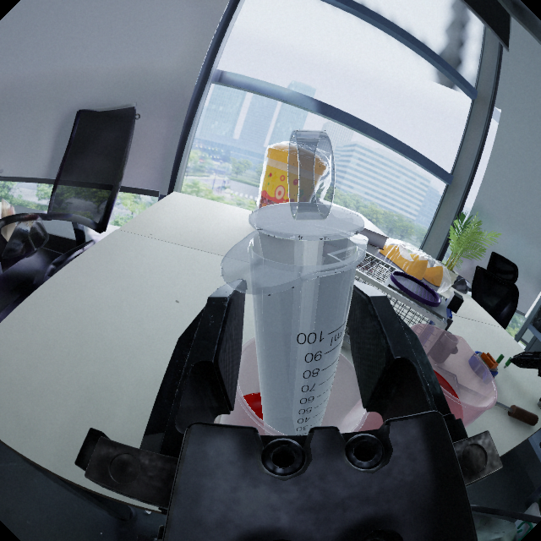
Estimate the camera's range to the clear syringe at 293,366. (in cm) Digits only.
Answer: 8.9
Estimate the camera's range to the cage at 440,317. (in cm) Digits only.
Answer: 24.9
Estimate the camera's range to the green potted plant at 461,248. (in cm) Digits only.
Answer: 70.7
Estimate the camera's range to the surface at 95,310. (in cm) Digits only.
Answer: 23.1
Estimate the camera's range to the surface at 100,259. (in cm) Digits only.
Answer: 31.5
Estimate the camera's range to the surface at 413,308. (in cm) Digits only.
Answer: 25.3
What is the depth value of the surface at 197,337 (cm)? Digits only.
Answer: 6.2
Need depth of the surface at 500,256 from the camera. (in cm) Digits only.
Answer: 104.5
